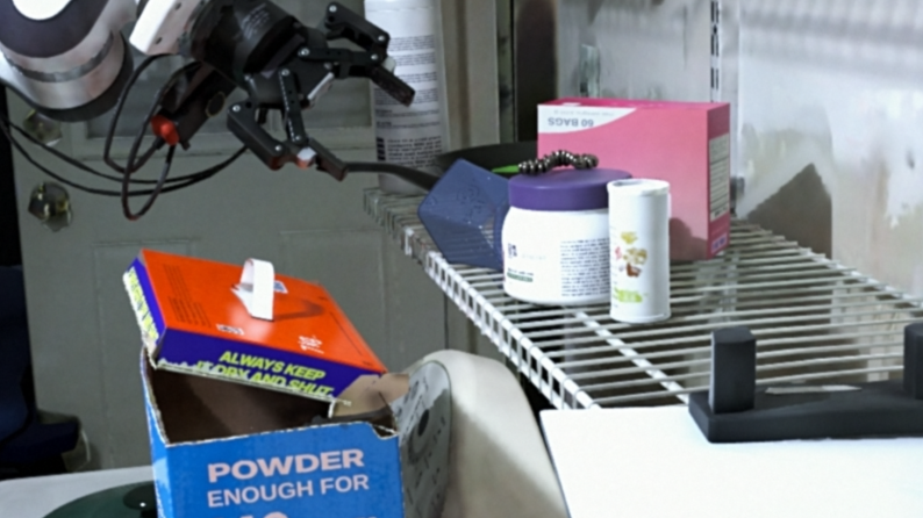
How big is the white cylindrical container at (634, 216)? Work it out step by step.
Actual size ≈ 8.6 cm
Opposite edges: (638, 196), (640, 322)
Size in pixels = √((640 − 638)² + (322 − 196)²) = 126 px
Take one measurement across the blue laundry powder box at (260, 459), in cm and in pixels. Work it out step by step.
Actual size ≈ 17.5 cm
Opposite edges: (152, 461), (399, 457)
Size in pixels = √((399 − 152)² + (461 − 457)²) = 247 px
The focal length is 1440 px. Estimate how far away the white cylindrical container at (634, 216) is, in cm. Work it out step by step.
Depth = focal length × actual size / size in pixels = 1440 × 8.6 / 126 = 98.3 cm
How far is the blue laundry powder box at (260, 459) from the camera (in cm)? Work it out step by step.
Depth = focal length × actual size / size in pixels = 1440 × 17.5 / 247 = 102.0 cm
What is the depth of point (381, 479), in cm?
100.2
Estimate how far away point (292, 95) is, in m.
1.154
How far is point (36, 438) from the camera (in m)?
2.706
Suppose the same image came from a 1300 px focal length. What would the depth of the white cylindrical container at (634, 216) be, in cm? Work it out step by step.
Depth = focal length × actual size / size in pixels = 1300 × 8.6 / 126 = 88.7 cm
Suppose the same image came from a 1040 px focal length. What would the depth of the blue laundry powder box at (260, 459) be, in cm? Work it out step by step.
Depth = focal length × actual size / size in pixels = 1040 × 17.5 / 247 = 73.7 cm
